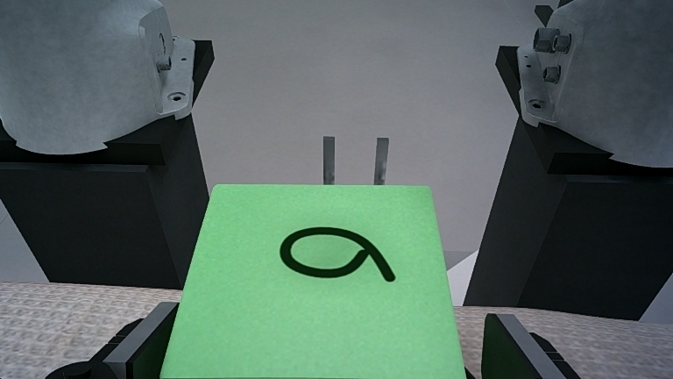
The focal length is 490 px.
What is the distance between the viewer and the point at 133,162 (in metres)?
0.426

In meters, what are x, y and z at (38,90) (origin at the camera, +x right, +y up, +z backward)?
(-0.231, 0.076, -0.382)

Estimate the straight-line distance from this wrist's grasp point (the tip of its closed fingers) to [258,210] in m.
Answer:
0.043

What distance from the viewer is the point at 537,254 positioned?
47.8 centimetres

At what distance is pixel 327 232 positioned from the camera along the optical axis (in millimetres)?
144

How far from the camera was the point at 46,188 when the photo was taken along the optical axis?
0.435m

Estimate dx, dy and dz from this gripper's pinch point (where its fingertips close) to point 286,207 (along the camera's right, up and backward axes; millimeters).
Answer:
(-15, 37, -3)

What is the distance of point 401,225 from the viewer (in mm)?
146

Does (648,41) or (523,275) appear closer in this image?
(648,41)

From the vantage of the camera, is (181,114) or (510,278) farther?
(510,278)

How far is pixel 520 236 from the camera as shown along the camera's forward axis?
0.523 m

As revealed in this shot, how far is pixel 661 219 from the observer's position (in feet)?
1.453

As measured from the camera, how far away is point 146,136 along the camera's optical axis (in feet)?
1.380

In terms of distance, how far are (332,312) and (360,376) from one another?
0.018 m

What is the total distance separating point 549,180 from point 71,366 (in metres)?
0.436

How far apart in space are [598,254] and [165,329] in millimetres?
461

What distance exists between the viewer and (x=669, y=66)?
1.194 feet

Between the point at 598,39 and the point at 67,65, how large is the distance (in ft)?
1.354

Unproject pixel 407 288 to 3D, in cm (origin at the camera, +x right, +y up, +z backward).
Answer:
(1.9, -2.6, -12.9)

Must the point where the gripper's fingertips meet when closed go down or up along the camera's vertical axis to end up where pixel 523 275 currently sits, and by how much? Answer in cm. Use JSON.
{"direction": "down", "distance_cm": 4.8}

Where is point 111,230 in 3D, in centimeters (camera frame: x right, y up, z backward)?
(-21.4, -3.9, -46.9)

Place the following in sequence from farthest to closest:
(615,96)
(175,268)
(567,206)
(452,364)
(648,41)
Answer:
1. (175,268)
2. (567,206)
3. (615,96)
4. (648,41)
5. (452,364)

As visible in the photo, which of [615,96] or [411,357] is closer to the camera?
[411,357]

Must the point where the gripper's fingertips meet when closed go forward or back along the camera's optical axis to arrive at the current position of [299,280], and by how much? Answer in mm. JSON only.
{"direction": "back", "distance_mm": 18}

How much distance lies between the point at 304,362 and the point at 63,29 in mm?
353

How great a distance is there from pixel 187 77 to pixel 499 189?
0.379 m

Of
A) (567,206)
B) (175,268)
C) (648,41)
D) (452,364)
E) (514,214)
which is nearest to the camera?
(452,364)
